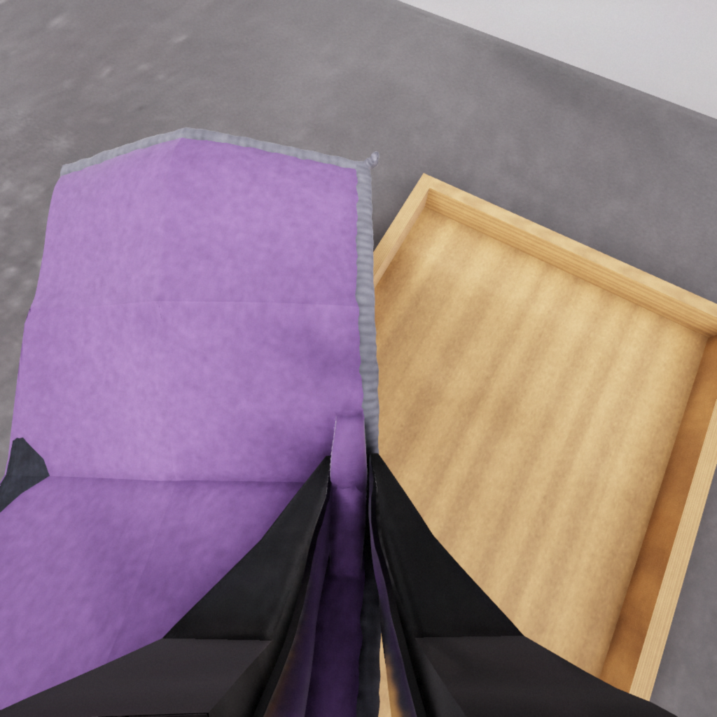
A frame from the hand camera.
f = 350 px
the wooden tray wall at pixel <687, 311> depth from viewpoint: 20 centimetres
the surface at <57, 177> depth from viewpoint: 25 centimetres
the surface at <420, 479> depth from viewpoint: 19 centimetres
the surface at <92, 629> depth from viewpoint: 9 centimetres
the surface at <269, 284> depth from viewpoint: 10 centimetres
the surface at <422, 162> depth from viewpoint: 25 centimetres
